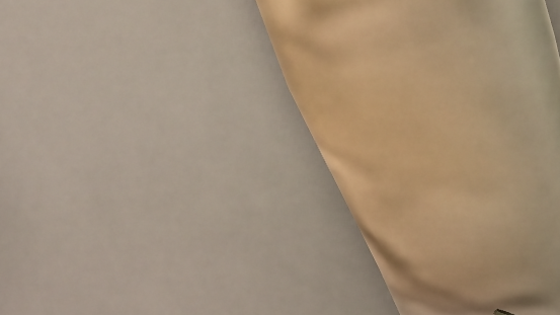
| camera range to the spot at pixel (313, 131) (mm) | 157 |
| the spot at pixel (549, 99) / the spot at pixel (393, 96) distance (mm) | 19 |
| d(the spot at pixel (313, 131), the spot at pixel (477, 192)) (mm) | 23 |
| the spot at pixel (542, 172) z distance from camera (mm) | 157 |
